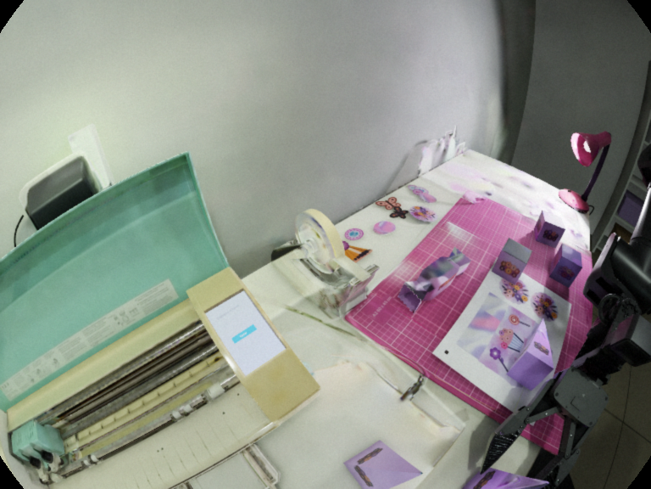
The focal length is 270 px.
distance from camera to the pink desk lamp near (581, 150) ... 57.1cm.
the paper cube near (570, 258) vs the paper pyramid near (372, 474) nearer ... The paper pyramid.
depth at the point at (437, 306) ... 43.6cm.
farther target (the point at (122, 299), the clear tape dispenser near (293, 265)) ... The clear tape dispenser near (293, 265).
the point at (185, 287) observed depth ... 34.9cm.
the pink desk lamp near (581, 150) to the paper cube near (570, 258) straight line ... 51.6cm.
